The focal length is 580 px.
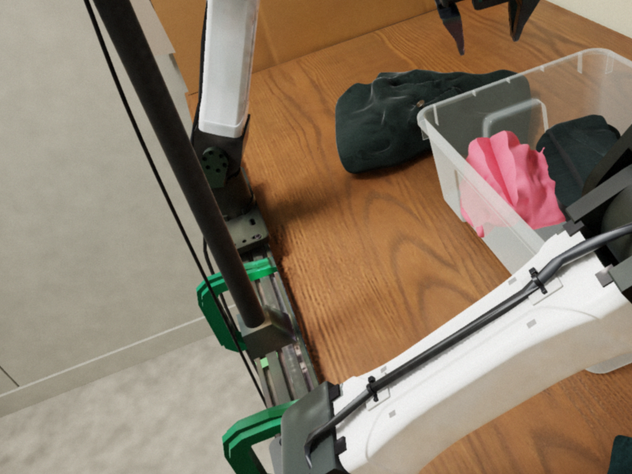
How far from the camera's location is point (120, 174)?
1417 mm

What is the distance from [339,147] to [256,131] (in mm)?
246

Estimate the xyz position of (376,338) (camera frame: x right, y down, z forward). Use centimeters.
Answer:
(7.0, 11.7, 67.1)

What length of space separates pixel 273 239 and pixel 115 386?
43.55 inches

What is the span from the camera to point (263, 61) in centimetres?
132.6

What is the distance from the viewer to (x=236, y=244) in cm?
79.4

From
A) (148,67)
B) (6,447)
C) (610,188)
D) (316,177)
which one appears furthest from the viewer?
(6,447)

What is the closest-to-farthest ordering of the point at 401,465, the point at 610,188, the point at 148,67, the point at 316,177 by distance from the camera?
the point at 610,188, the point at 401,465, the point at 148,67, the point at 316,177

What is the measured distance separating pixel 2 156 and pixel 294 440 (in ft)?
3.893

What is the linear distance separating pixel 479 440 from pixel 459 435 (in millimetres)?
213

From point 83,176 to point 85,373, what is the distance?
25.91 inches

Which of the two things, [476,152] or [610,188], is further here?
[476,152]

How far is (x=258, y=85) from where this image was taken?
1.277 meters

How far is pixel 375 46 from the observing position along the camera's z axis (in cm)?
128.8

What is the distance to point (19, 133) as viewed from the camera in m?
1.299

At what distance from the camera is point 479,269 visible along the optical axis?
713mm

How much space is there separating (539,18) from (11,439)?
1737 millimetres

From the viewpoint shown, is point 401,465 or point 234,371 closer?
point 401,465

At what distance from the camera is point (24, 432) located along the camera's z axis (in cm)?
167.9

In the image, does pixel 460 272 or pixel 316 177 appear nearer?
pixel 460 272

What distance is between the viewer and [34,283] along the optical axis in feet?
4.999

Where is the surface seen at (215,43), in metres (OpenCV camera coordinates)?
(-0.115, -0.222, 0.676)

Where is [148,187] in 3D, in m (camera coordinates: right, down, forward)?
(-0.414, -0.121, 1.456)
